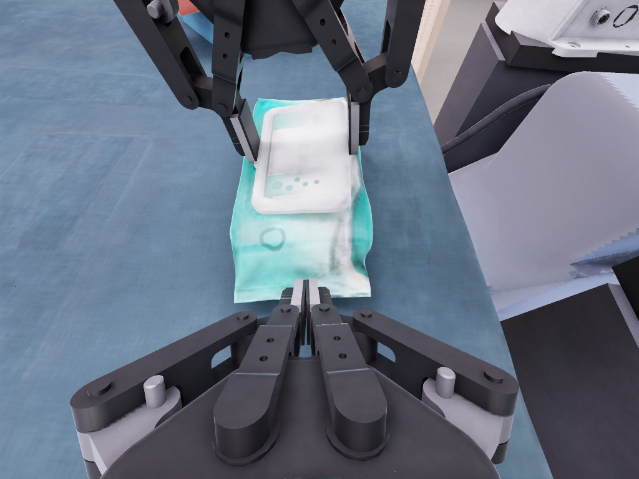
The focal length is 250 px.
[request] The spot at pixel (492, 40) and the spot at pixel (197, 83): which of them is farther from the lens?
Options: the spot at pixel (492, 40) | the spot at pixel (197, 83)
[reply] the spot at pixel (492, 40)
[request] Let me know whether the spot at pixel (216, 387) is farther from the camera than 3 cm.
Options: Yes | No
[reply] Yes
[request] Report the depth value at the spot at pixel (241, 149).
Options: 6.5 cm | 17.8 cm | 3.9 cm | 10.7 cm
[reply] 17.8 cm
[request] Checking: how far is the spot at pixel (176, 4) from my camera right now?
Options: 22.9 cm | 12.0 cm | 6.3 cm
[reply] 12.0 cm
